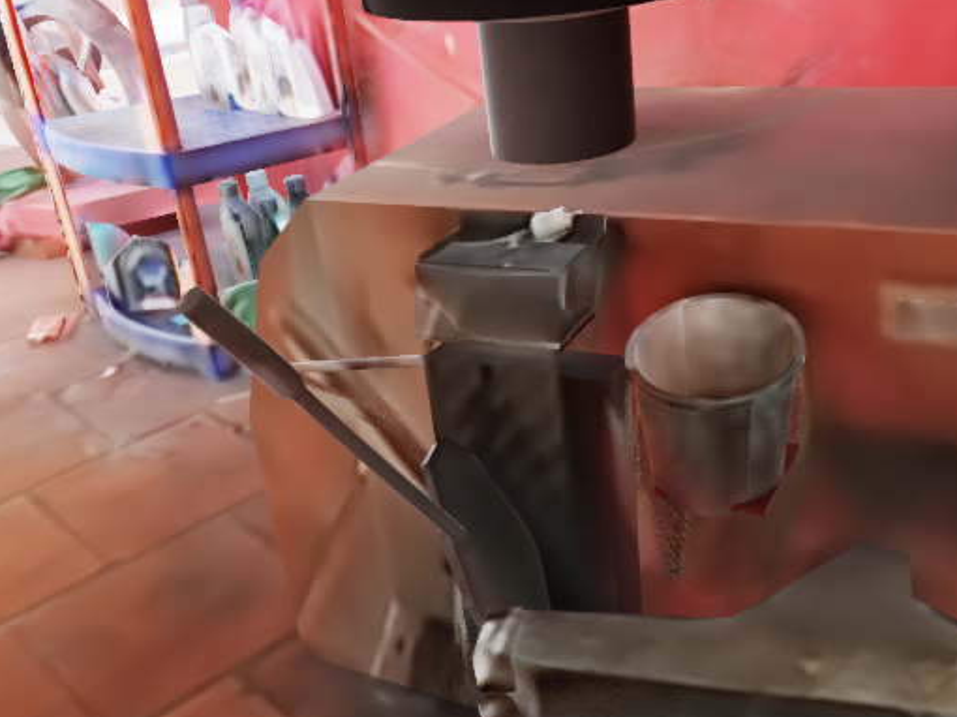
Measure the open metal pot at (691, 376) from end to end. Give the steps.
Actual span ≈ 16.5 cm
Endpoints: (715, 293), (715, 515)
Span in pixels = 515 - 293 = 222 px
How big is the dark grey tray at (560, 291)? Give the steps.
Actual span ≈ 14.5 cm
Endpoints: (414, 267), (598, 286)
Span in pixels = √((598 - 414)² + (286 - 267)²) = 185 px
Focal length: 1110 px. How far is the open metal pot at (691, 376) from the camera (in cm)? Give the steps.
Depth = focal length × actual span / span in pixels = 1110 × 16.5 / 222 = 82.5 cm
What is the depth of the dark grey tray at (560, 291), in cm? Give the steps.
Depth = focal length × actual span / span in pixels = 1110 × 14.5 / 185 = 87.0 cm
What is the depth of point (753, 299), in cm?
82.4
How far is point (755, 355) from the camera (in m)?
0.84
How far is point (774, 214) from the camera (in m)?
0.82
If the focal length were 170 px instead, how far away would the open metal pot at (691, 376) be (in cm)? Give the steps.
Depth = focal length × actual span / span in pixels = 170 × 16.5 / 222 = 12.6 cm
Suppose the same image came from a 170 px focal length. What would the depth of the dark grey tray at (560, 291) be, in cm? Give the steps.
Depth = focal length × actual span / span in pixels = 170 × 14.5 / 185 = 13.3 cm
